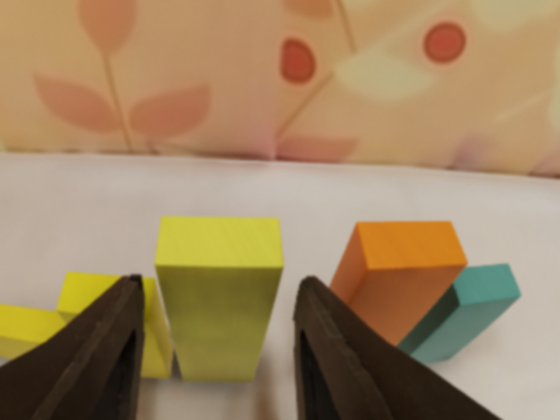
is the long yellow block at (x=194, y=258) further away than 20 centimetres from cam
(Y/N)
N
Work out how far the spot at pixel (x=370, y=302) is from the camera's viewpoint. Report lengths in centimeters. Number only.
10.0
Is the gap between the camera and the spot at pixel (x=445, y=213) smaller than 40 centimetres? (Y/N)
Y
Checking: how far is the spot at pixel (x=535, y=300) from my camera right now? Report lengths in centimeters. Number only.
19.2
